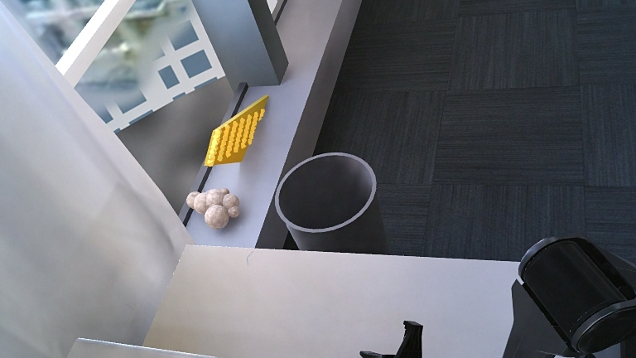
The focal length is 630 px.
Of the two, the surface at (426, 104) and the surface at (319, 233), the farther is the surface at (426, 104).
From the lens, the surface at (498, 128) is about 2.33 m away.
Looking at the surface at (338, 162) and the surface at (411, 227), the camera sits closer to the surface at (338, 162).
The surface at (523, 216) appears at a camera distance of 2.04 m.
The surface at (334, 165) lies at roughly 1.72 m from the camera.
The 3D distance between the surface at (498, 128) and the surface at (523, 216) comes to 0.43 m.
